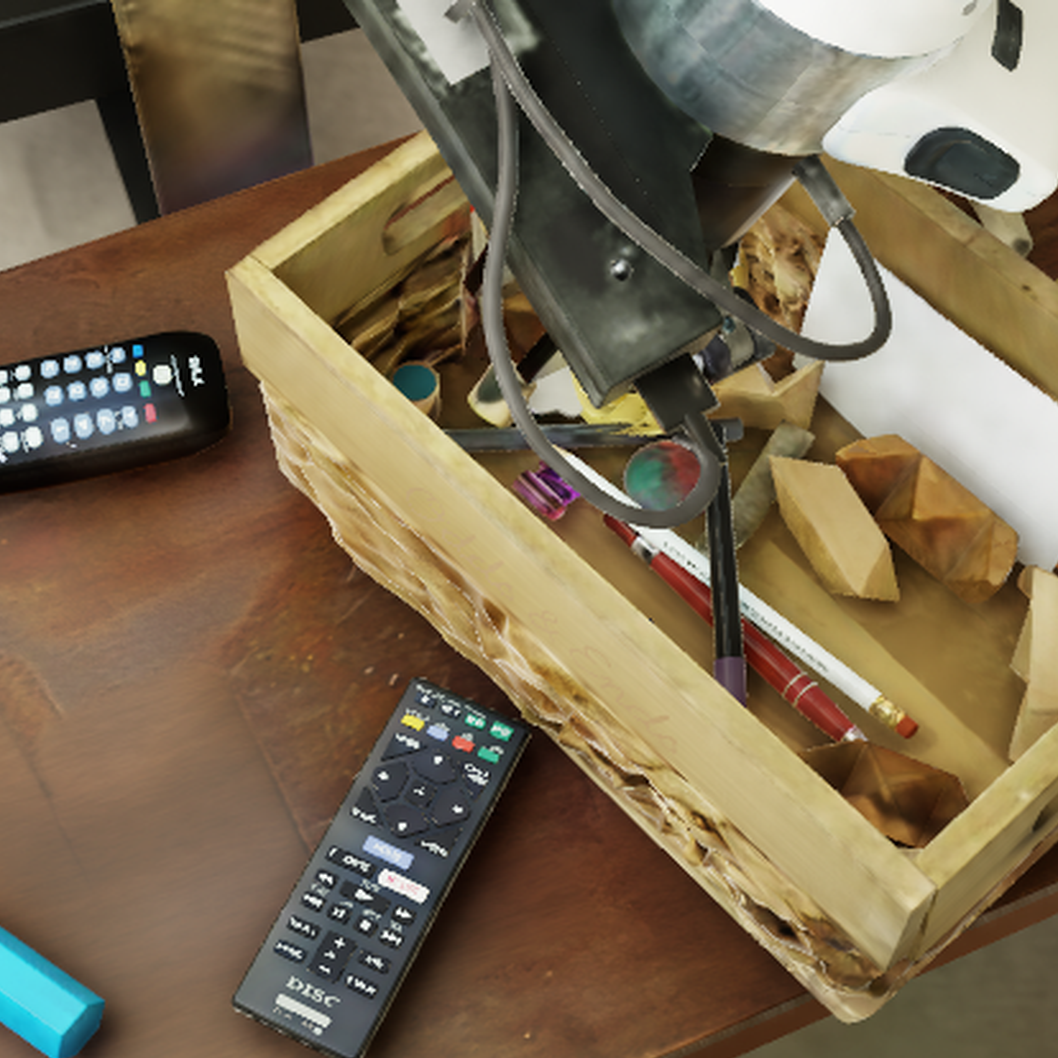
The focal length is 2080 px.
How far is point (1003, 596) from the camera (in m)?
0.735
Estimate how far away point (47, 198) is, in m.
1.566
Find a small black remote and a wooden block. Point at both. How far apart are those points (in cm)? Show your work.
Small black remote: pixel (356, 936), depth ≈ 66.5 cm
Wooden block: pixel (811, 512), depth ≈ 72.8 cm
Offset in the image plane ≈ 20.8 cm
Depth offset = 72.8 - 66.5 = 6.3 cm
Straight-line distance = √(offset in the image plane² + depth offset²) = √(20.8² + 6.3²) = 21.7 cm
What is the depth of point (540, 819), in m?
0.705
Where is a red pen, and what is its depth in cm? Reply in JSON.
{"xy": [819, 709], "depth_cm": 70.1}
